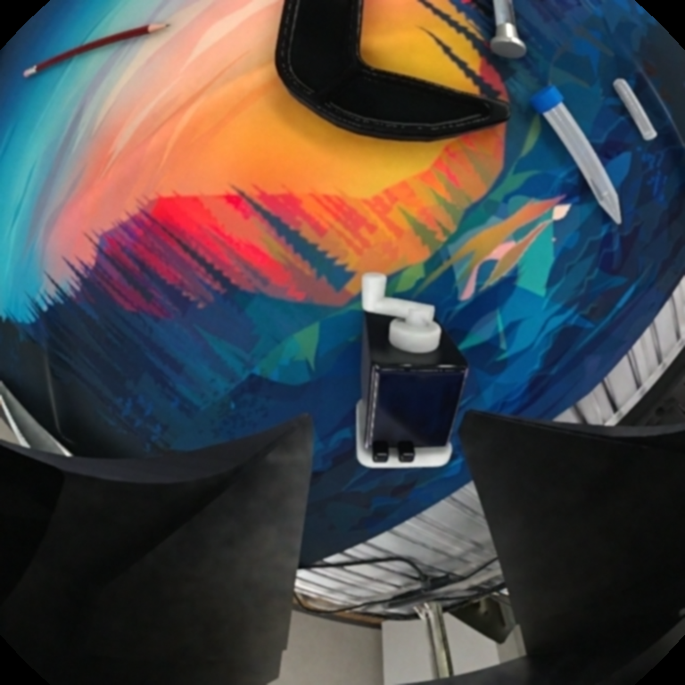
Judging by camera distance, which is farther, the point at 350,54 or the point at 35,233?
the point at 35,233

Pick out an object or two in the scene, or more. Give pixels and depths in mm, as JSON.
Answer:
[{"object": "clear tube", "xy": [565, 127], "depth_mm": 126}]

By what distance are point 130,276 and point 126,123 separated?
4.57 inches

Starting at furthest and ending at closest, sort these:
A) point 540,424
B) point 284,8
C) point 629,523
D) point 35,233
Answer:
point 35,233 > point 284,8 > point 540,424 > point 629,523

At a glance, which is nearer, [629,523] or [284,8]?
[629,523]

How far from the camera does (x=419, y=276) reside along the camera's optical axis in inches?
7.43

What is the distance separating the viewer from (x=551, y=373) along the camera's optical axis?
8.51 inches

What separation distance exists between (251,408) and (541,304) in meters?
0.235

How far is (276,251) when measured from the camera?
0.605ft

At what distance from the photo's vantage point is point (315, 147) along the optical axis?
157 millimetres

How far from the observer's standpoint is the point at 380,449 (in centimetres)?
13.8

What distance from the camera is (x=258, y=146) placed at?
15.7 centimetres

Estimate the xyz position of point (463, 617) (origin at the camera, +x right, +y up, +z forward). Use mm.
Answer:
(474, -1079, 810)

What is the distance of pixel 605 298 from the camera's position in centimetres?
18.7

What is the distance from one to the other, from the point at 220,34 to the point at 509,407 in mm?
355

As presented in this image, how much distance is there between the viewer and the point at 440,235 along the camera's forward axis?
177 millimetres

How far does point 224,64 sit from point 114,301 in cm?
19.2

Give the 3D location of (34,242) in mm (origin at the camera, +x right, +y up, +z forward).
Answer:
(-285, 93, 174)
